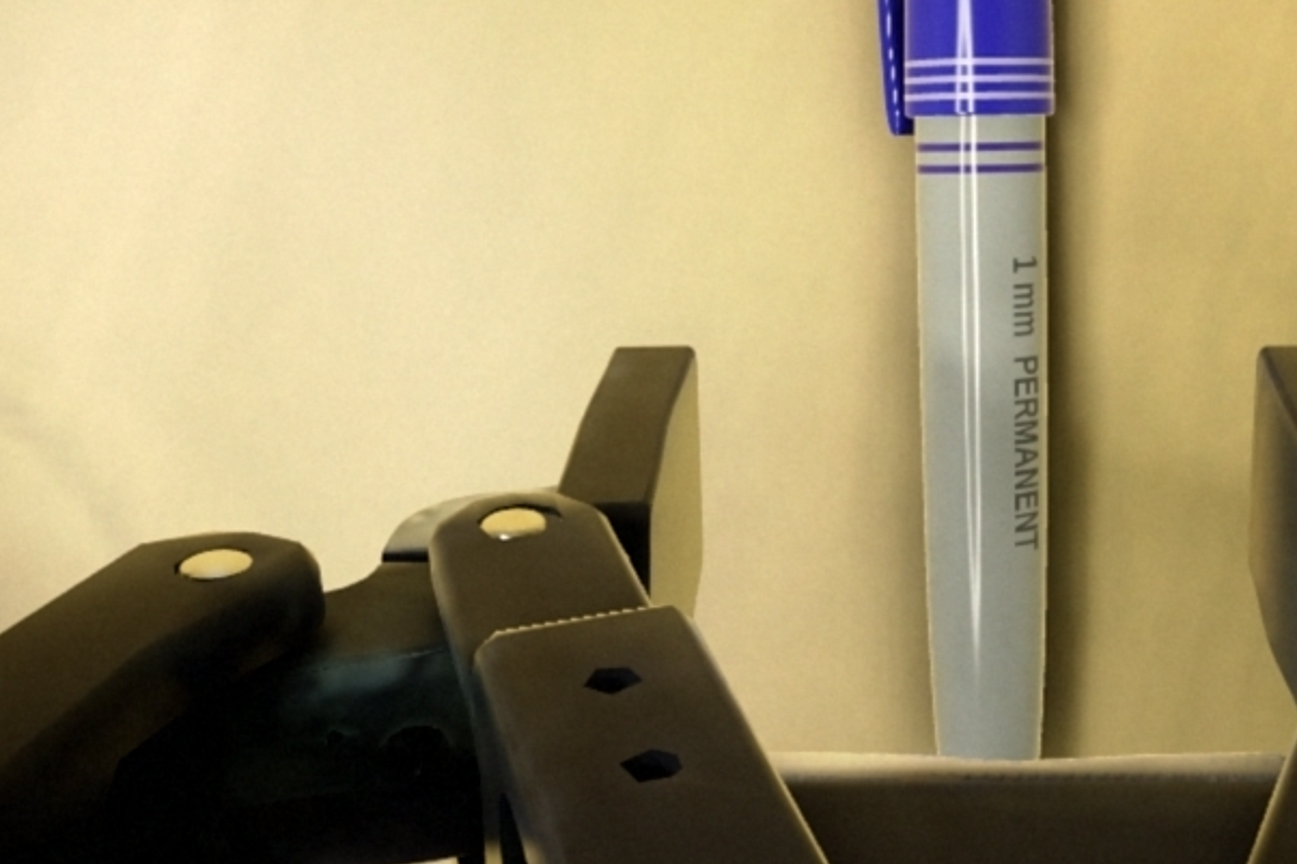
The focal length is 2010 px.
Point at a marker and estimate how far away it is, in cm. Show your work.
Position in the image: (1002, 444)
Endpoints: (922, 438), (1046, 436)
Size in the image = sqrt((1046 - 922)^2 + (438 - 436)^2) = 124 px
Actual size: about 1.5 cm
Depth = focal length * actual size / size in the image = 2010 * 1.5 / 124 = 24.3 cm
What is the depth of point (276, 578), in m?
0.126
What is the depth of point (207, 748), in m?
0.127
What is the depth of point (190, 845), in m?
0.130
